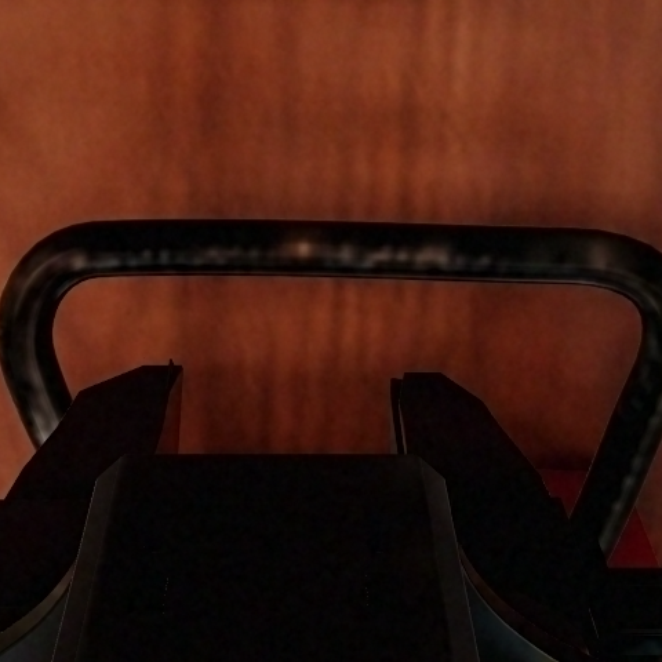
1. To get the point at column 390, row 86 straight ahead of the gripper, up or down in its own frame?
Up.
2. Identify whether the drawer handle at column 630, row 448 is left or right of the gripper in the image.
Right.
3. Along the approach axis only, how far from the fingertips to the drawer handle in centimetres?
0.8 centimetres.
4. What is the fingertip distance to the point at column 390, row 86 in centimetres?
6.3 centimetres.
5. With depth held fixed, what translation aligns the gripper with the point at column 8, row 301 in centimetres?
Left by 3.9 centimetres, then up by 1.3 centimetres.
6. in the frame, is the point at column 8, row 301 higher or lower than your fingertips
Higher.
